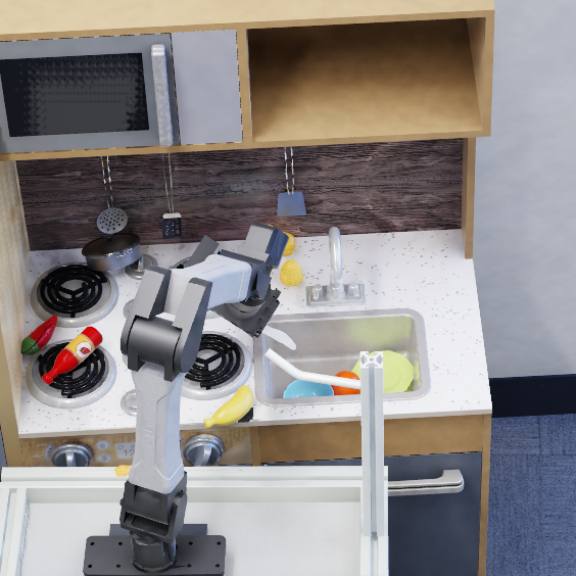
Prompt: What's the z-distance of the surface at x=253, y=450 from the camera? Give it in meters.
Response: 3.75

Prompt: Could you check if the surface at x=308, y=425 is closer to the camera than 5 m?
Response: yes

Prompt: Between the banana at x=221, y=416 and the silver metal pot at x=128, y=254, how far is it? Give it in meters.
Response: 0.35

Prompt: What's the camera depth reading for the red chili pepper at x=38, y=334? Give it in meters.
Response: 3.79

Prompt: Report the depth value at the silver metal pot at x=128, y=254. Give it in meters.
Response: 3.87

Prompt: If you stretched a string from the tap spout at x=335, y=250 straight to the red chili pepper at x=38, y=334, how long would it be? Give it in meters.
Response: 0.48

